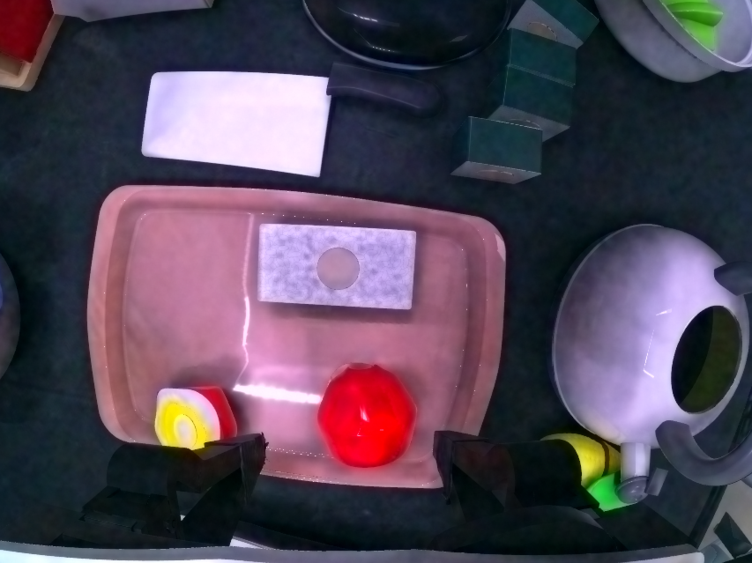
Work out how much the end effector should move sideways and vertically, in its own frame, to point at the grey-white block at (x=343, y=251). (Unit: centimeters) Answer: In gripper coordinates, pointing the fingers straight at the grey-white block at (x=343, y=251) calls for a shift of 0.3 centimeters to the left and 8.5 centimeters up.
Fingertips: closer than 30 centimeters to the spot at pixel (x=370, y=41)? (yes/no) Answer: Yes.
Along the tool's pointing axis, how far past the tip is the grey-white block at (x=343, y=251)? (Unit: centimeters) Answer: 1.8 centimeters in the pointing direction.
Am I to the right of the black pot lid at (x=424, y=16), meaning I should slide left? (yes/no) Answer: No.
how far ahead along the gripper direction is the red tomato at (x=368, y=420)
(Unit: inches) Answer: Approx. 1.0 inches.
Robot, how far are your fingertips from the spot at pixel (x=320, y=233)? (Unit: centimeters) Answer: The fingertips are 9.6 centimeters from the spot at pixel (x=320, y=233).
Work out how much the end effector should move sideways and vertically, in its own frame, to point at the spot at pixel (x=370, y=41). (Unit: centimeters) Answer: The sideways and vertical offset from the gripper's axis to the spot at pixel (x=370, y=41) is 1.0 centimeters to the right and 19.4 centimeters up.
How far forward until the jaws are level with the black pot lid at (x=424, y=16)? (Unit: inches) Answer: Roughly 0.5 inches.
